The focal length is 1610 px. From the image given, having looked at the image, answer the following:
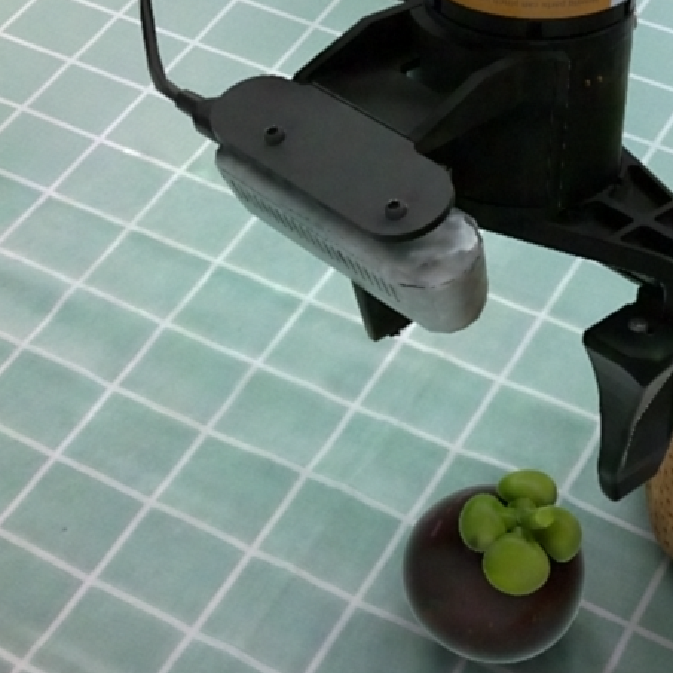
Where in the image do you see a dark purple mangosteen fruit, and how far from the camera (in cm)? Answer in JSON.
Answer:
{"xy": [496, 590], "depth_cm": 53.8}

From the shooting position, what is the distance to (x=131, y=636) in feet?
1.95

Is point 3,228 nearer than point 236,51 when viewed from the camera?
Yes

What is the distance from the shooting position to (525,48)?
40.4 centimetres

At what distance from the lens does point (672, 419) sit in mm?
469

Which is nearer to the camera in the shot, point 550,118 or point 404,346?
point 550,118

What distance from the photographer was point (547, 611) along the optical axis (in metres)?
0.54

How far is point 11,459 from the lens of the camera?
0.65 m

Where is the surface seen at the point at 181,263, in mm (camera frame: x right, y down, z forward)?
(-68, -32, 711)

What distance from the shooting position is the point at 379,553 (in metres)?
0.61

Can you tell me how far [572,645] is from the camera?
580mm

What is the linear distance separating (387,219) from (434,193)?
0.01 m

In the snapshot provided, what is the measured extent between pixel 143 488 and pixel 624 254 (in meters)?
0.28

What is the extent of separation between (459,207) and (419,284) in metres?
0.07

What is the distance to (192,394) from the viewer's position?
26.17 inches

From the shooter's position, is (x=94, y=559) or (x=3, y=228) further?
(x=3, y=228)

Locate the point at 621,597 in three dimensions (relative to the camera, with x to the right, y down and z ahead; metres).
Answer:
(0.105, 0.096, 0.590)

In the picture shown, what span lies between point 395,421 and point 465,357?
0.04m
